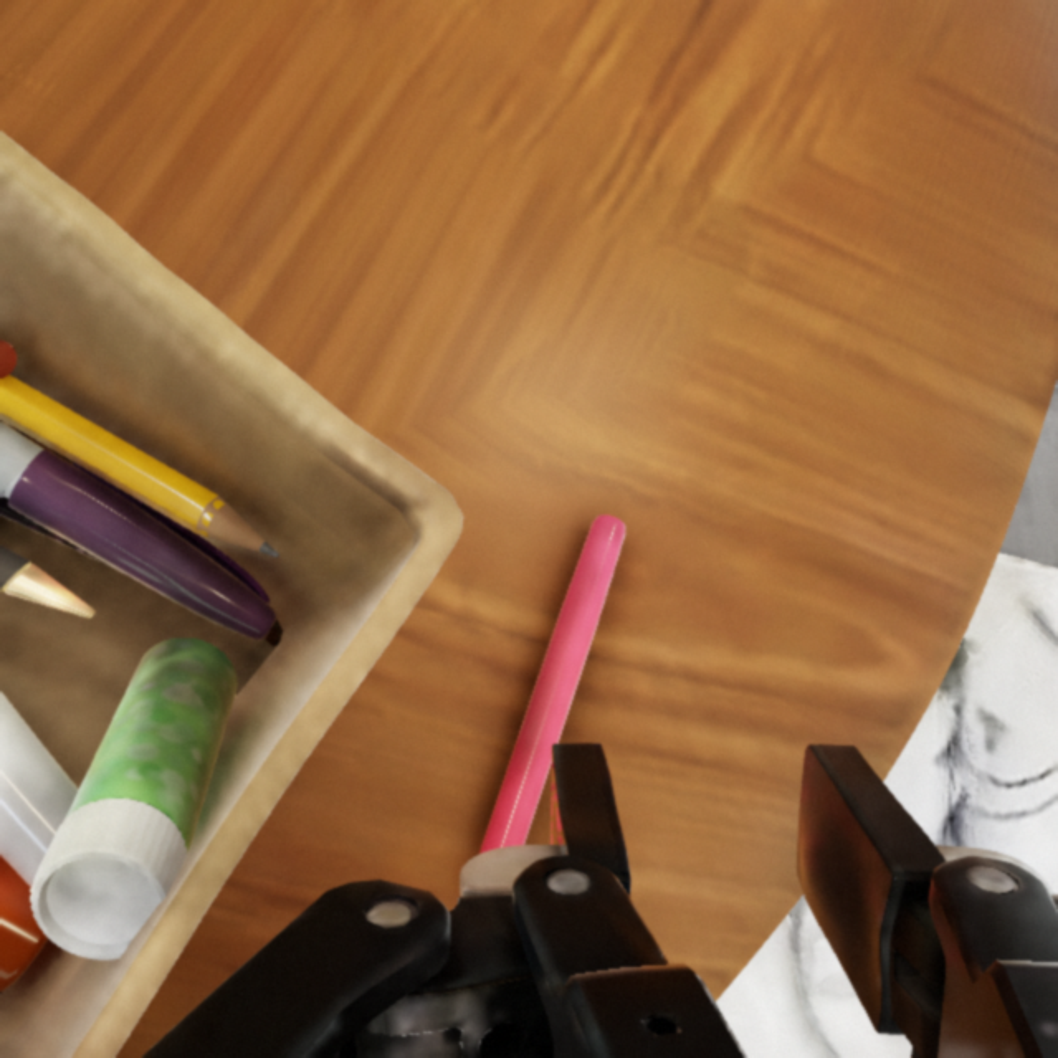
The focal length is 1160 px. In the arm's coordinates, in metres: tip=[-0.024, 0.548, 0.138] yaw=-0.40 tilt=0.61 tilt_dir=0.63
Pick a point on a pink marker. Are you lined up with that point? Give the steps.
Pink marker: at (587, 581)
Going straight down, the gripper lands at: (451, 825)
Error right in the picture ≈ 0.031 m
Error up in the picture ≈ 0.058 m
Picture right, in the arm's axes = (cos(yaw), sin(yaw)) = (cos(-0.40), sin(-0.40)) = (0.921, -0.389)
Picture up, in the arm's axes = (-sin(yaw), cos(yaw)) = (0.389, 0.921)
Move = error right · picture right + error up · picture up = 0.031 · (0.921, -0.389) + 0.058 · (0.389, 0.921) = (0.051, 0.041) m
Target = tip + move = (-0.024, 0.548) + (0.051, 0.041) = (0.027, 0.589) m
Distance to move = √(0.051² + 0.041²) = 0.065 m
Lined up (within 0.02 m)? 0.065 ≥ 0.02, so no
